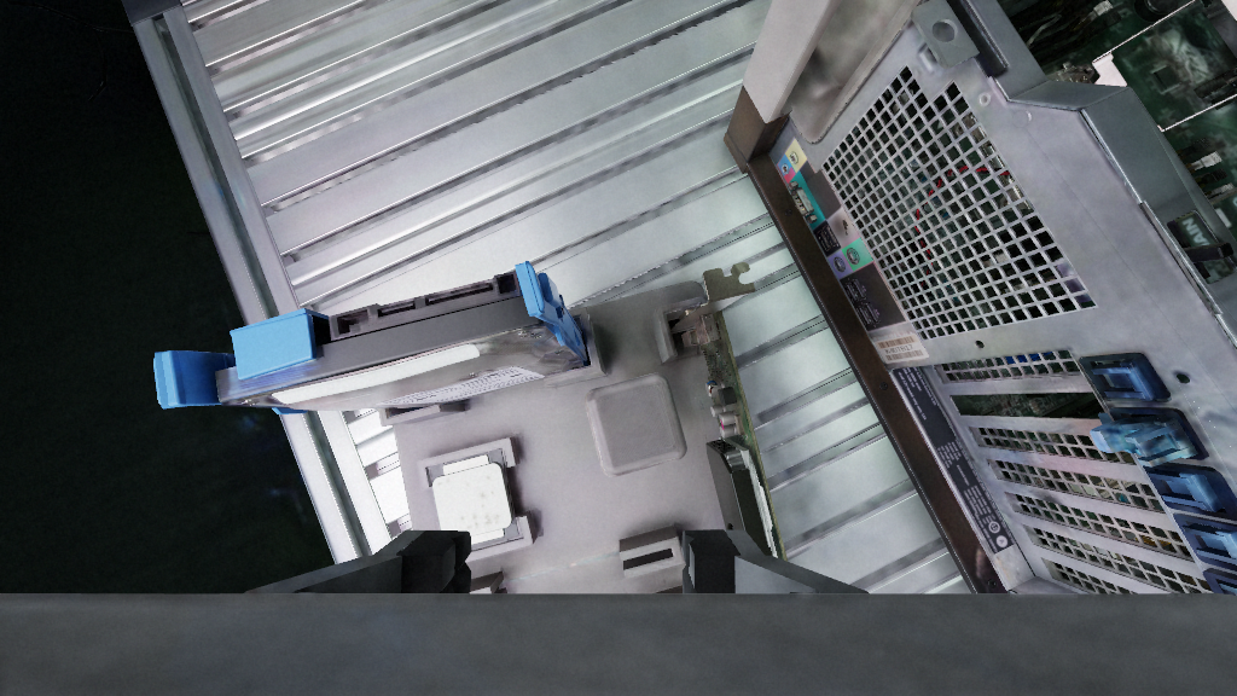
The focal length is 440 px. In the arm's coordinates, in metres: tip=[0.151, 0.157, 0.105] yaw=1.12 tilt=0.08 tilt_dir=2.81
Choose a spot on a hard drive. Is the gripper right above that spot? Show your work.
Hard drive: at (381, 370)
Where the gripper would land: (604, 460)
Gap right in the image ≈ -0.064 m
Gap up in the image ≈ 0.047 m
Image right, in the arm's axes = (cos(yaw), sin(yaw)) = (cos(1.12), sin(1.12)) = (0.436, 0.900)
Image up, in the arm's axes = (-sin(yaw), cos(yaw)) = (-0.900, 0.436)
Move = gap right × image right + gap up × image up = -0.064 × (0.436, 0.900) + 0.047 × (-0.900, 0.436) = (-0.070, -0.037) m
New position = tip + move = (0.151, 0.157) + (-0.070, -0.037) = (0.081, 0.120) m
Length of the move = √((-0.070)² + (-0.037)²) = 0.079 m
Lined up (within 0.02 m)? 0.079 ≥ 0.02, so no
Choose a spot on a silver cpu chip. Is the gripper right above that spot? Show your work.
Silver cpu chip: at (462, 503)
Where the gripper would land: (604, 460)
Gap right in the image ≈ -0.085 m
Gap up in the image ≈ -0.024 m
Image right, in the arm's axes = (cos(yaw), sin(yaw)) = (cos(1.12), sin(1.12)) = (0.436, 0.900)
Image up, in the arm's axes = (-sin(yaw), cos(yaw)) = (-0.900, 0.436)
Move = gap right × image right + gap up × image up = -0.085 × (0.436, 0.900) + (-0.024) × (-0.900, 0.436) = (-0.015, -0.087) m
New position = tip + move = (0.151, 0.157) + (-0.015, -0.087) = (0.136, 0.070) m
Length of the move = √((-0.015)² + (-0.087)²) = 0.088 m
Lined up (within 0.02 m)? 0.088 ≥ 0.02, so no
